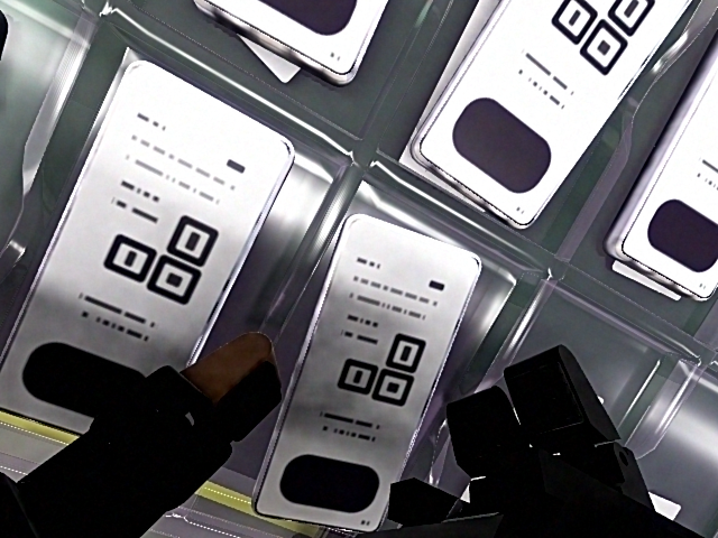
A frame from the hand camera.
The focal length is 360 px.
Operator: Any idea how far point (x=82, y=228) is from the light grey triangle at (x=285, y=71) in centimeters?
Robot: 9.3cm
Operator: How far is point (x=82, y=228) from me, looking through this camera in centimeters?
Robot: 12.7cm
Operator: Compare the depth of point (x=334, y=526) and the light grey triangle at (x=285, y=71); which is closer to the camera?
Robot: the light grey triangle at (x=285, y=71)
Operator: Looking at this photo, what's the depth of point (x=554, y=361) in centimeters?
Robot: 12.3cm
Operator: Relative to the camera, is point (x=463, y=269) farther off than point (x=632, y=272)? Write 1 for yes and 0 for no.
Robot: 0
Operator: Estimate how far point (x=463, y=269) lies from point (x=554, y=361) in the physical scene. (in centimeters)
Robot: 4.8cm
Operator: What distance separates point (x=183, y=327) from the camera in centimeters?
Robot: 13.8cm
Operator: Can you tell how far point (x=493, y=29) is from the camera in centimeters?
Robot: 13.2cm
